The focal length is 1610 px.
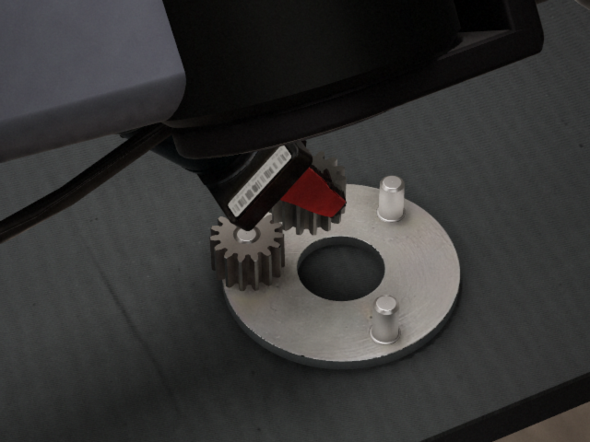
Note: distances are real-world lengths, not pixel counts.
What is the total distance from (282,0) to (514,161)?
0.612m

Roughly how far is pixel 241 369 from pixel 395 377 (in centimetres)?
8.5

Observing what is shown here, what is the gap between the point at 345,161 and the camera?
1.001 m

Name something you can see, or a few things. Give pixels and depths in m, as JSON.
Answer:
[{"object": "silver carrier plate", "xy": [407, 307], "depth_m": 0.909}, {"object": "metal gear", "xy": [262, 263], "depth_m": 0.910}]

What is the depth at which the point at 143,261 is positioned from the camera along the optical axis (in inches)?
37.18

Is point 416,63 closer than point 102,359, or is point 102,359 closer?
point 416,63

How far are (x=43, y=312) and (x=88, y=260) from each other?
0.046 metres

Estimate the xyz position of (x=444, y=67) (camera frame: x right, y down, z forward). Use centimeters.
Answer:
(4.0, -4.1, 42.6)

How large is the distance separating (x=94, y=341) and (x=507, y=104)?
316 mm

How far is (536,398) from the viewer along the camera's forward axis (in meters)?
0.879

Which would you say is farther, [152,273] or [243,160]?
[152,273]

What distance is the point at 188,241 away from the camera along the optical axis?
3.134 ft

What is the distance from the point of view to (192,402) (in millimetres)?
873

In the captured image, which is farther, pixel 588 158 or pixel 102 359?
pixel 588 158

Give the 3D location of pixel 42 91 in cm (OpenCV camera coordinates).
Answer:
(-6.7, -3.4, 42.9)

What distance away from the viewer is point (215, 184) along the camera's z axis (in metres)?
0.798

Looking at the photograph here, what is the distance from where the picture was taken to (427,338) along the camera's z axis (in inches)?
35.33

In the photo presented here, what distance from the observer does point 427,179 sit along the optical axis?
3.249 feet
